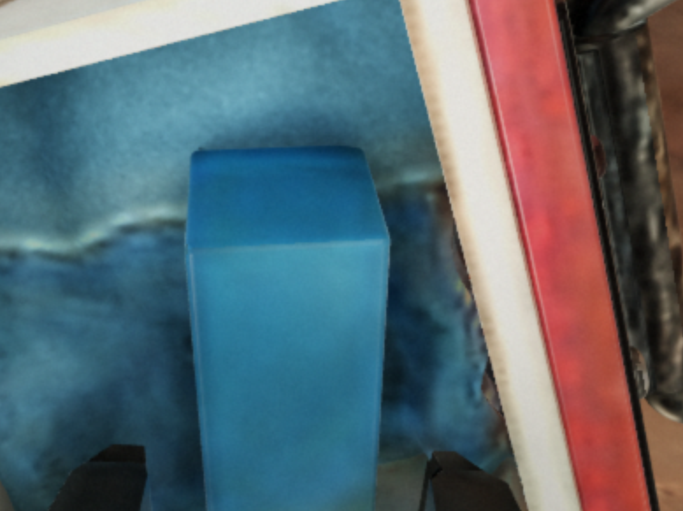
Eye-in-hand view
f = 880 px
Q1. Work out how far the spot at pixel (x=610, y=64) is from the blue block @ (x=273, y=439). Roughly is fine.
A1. 3 in.

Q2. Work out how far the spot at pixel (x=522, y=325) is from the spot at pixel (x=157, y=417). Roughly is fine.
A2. 4 in.

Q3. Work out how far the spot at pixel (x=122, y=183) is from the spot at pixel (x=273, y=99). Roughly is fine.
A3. 1 in.

